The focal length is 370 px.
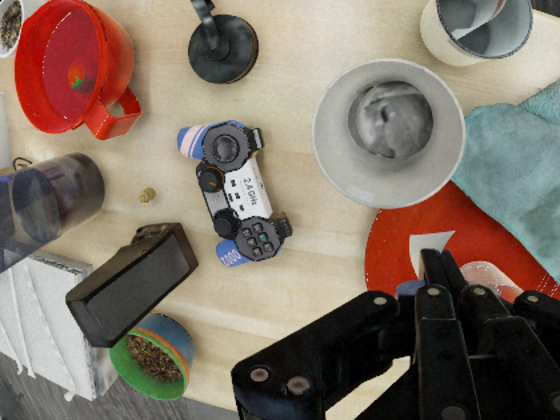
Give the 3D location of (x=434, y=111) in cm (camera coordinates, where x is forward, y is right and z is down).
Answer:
(27.8, 12.4, -8.2)

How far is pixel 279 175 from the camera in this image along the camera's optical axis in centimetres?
37.5

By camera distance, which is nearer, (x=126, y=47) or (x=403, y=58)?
(x=403, y=58)

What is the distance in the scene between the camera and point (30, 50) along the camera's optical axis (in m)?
0.331

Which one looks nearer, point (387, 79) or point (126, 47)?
point (387, 79)

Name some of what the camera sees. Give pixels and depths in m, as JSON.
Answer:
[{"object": "tall white cup", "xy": [347, 146], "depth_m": 0.323}, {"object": "translucent water bottle", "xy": [46, 196], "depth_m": 0.339}, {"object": "red container", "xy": [44, 42], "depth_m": 0.343}]

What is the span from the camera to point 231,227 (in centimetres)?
34.5

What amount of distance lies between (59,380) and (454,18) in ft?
2.398

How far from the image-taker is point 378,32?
0.306 meters

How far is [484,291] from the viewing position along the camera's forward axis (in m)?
0.108

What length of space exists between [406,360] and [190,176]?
33.5 centimetres

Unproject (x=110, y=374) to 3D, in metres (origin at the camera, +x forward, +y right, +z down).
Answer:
(0.533, -0.290, 0.263)

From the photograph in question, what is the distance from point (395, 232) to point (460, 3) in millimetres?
230

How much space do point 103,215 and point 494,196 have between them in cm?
45.1

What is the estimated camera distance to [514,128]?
25.9 cm

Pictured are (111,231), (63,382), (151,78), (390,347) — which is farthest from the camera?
(63,382)

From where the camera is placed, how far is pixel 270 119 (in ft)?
1.176

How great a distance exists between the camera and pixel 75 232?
47.6 centimetres
